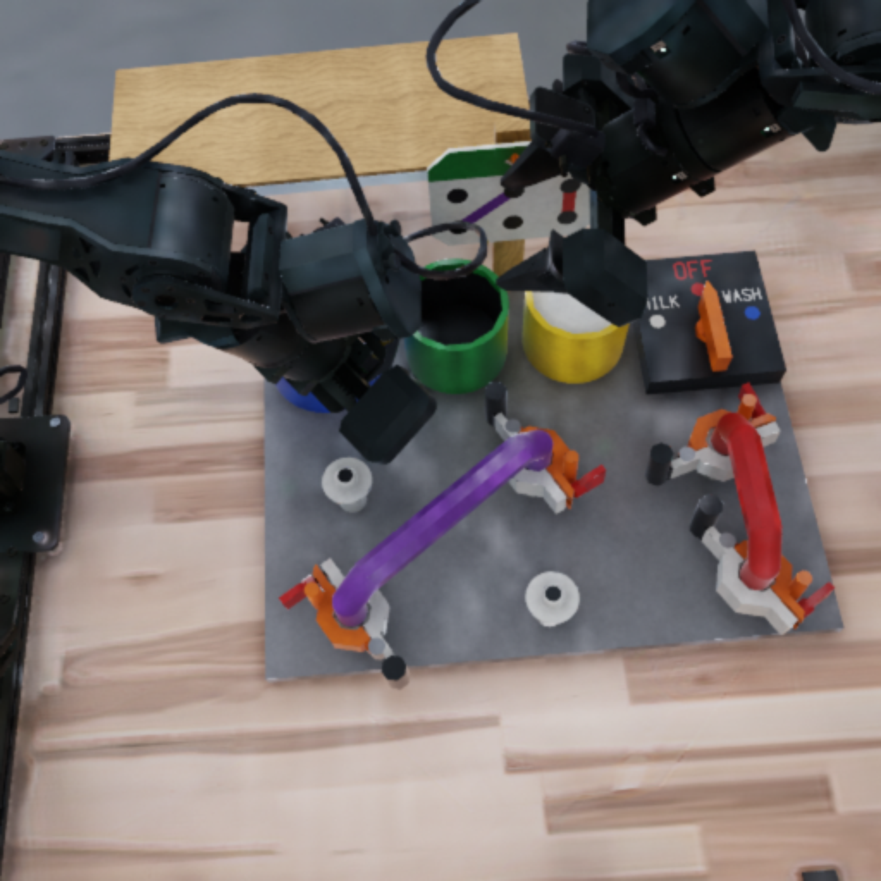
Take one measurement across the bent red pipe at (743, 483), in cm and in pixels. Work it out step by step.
True span ≈ 13.3 cm
Edges: (727, 413), (769, 588)
Span in pixels = √((769 − 727)² + (588 − 413)²) = 180 px
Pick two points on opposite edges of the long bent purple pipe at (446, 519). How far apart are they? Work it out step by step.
True span ≈ 20.6 cm
Edges: (336, 620), (543, 431)
Span in pixels = √((543 − 336)² + (620 − 431)²) = 280 px
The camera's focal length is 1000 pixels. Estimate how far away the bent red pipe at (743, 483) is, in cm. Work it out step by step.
Distance = focal length × true span / span in pixels = 1000 × 13.3 / 180 = 73.9 cm
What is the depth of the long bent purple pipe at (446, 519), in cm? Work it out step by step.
Distance = focal length × true span / span in pixels = 1000 × 20.6 / 280 = 73.6 cm
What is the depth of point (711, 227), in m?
0.953
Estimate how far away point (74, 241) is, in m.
0.505
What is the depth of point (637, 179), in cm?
58.6
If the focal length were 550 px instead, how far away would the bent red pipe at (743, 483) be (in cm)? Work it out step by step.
Distance = focal length × true span / span in pixels = 550 × 13.3 / 180 = 40.6 cm
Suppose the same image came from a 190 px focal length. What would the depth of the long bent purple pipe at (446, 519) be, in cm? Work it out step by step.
Distance = focal length × true span / span in pixels = 190 × 20.6 / 280 = 14.0 cm
